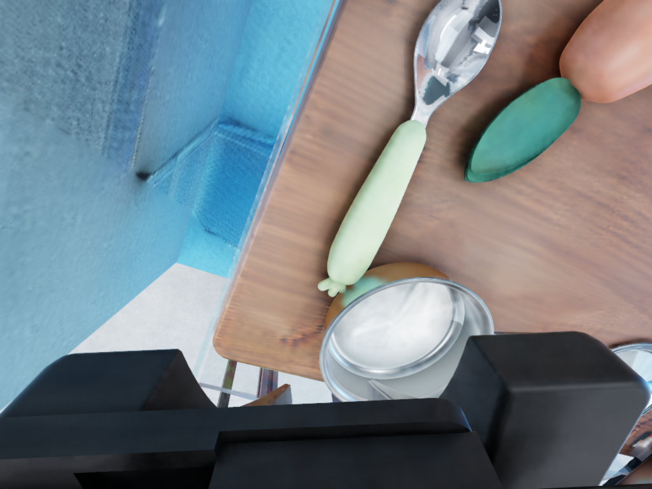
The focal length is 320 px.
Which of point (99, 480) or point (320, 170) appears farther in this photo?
point (320, 170)

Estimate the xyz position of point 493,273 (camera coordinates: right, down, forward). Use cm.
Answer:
(10.3, 1.8, 19.5)

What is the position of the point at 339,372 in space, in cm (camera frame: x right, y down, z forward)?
(0.8, 8.0, 19.7)

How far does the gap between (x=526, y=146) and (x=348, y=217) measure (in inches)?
3.43

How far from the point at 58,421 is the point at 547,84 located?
183 millimetres

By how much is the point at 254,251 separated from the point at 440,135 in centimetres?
11.3

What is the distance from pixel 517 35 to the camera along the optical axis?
0.466 ft

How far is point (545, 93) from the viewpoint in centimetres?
13.7

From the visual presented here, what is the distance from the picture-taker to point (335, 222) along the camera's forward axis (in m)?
0.17

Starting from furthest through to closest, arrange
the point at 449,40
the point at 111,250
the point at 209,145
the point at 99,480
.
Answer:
the point at 209,145, the point at 111,250, the point at 449,40, the point at 99,480

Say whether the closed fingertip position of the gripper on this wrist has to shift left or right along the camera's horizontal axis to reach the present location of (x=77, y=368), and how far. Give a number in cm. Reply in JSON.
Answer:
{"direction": "left", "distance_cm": 3.7}

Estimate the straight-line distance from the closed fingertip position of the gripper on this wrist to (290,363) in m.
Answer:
0.06

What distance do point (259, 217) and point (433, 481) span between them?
148 millimetres

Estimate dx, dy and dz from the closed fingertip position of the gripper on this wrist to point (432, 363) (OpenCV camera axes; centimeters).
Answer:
(7.0, 1.1, 6.3)

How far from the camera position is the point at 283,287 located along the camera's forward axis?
0.606 ft

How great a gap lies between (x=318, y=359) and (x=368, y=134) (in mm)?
143

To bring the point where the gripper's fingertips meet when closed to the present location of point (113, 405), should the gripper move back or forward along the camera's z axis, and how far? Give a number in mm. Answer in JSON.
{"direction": "back", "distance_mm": 111}

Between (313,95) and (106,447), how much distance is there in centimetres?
14.3

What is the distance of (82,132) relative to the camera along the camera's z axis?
0.18 meters

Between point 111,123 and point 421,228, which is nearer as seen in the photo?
point 421,228

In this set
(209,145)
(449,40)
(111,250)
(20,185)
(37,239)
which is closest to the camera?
(449,40)

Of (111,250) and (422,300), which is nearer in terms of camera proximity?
(422,300)

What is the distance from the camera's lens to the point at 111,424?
1.45 inches

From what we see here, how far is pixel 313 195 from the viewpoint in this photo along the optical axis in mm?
164

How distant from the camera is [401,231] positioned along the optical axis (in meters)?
0.18

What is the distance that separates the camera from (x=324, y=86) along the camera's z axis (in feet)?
0.47

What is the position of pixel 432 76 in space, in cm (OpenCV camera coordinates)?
(4.8, -7.6, 14.3)
